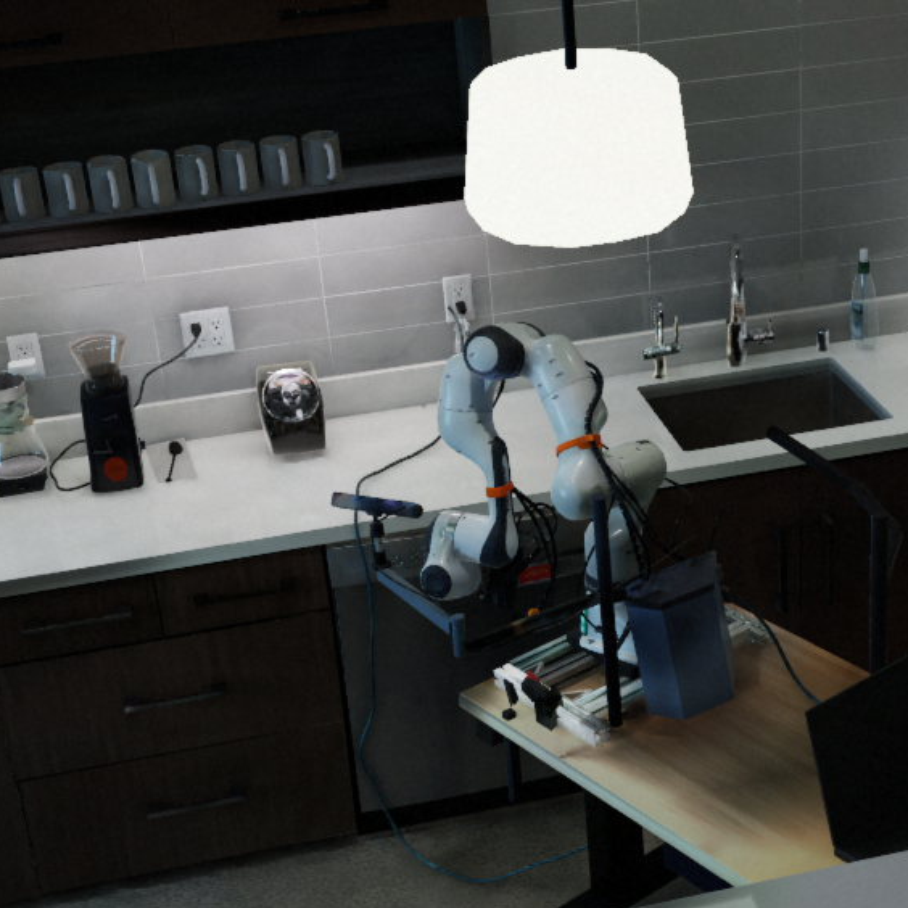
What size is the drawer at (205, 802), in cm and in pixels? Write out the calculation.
True size ≈ 72.7 cm
Edge pixels: (29, 838), (349, 774)
Size in pixels = √((349 - 29)² + (838 - 774)²) = 326 px
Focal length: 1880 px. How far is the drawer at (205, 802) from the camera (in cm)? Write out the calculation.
Distance from the camera = focal length × true size / size in pixels = 1880 × 72.7 / 326 = 419.3 cm
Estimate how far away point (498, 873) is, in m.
4.375
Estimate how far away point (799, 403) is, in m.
4.853
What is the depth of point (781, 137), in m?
4.639
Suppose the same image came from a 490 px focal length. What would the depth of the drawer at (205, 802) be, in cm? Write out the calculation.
Distance from the camera = focal length × true size / size in pixels = 490 × 72.7 / 326 = 109.3 cm
